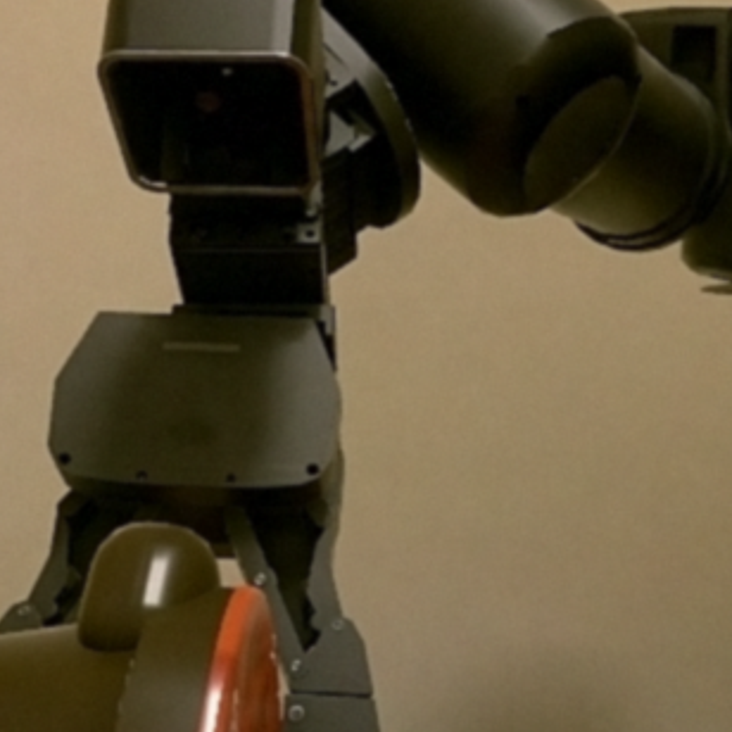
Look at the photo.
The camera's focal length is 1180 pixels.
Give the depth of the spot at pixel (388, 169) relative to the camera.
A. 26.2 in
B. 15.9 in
B

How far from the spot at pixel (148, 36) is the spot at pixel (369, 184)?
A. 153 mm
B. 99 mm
A

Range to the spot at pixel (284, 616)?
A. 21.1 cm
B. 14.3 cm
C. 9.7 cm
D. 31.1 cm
D

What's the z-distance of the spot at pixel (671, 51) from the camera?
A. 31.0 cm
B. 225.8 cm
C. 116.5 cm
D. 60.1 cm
D

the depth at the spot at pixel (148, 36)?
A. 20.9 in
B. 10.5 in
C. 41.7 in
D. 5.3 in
B

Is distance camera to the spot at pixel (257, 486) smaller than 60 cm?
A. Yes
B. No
A

